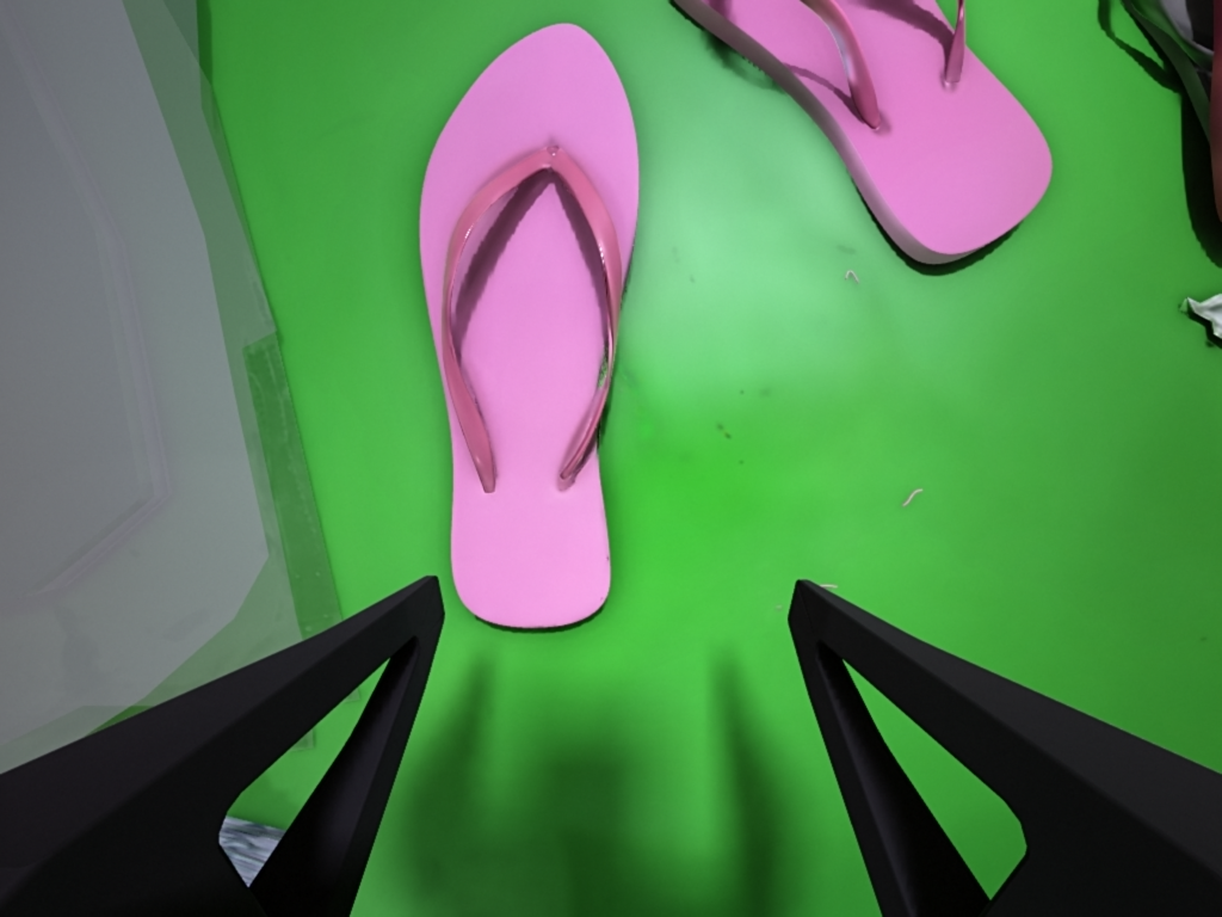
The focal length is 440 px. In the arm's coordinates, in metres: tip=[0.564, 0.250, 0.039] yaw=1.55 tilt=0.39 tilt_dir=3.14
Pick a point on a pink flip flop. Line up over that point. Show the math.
Pink flip flop: pixel (537, 324)
Going straight down, the gripper lands at: (615, 525)
Offset right in the picture ~ -0.035 m
Offset up in the picture ~ 0.091 m
Picture right, in the arm's axes = (cos(yaw), sin(yaw)) = (cos(1.55), sin(1.55)) = (0.021, 1.000)
Picture up, in the arm's axes = (-sin(yaw), cos(yaw)) = (-1.000, 0.021)
Move = offset right * picture right + offset up * picture up = -0.035 * (0.021, 1.000) + 0.091 * (-1.000, 0.021) = (-0.092, -0.033) m
New position = tip + move = (0.564, 0.250) + (-0.092, -0.033) = (0.472, 0.217) m
Distance to move = sqrt((-0.092)**2 + (-0.033)**2) = 0.098 m
Lined up to begin with (within 0.02 m)? 0.098 >= 0.02, so no
